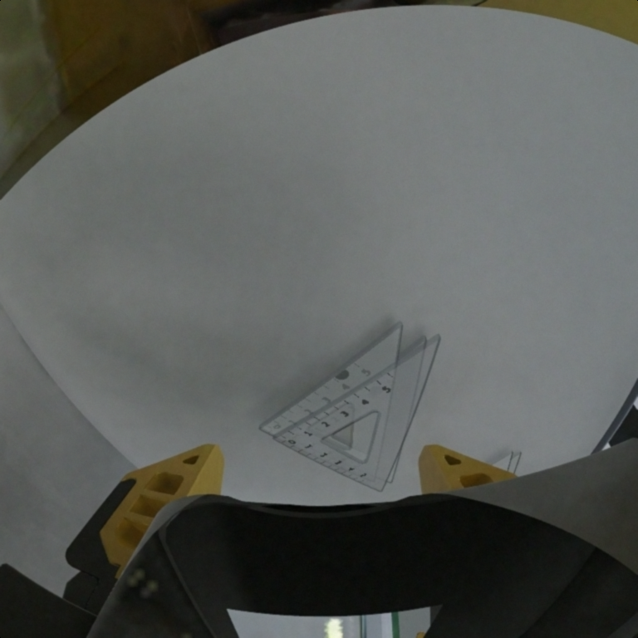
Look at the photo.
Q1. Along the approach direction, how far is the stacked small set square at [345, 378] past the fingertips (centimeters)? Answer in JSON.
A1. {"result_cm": 1.6}

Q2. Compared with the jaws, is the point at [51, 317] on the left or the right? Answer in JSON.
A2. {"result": "left"}

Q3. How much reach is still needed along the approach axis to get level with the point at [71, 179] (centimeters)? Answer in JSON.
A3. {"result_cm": 2.3}

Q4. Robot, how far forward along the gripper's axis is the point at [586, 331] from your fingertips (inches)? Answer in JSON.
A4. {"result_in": 0.7}

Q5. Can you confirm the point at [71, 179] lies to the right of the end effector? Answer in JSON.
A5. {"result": false}

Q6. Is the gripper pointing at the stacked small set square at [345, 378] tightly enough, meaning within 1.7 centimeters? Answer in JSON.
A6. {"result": false}

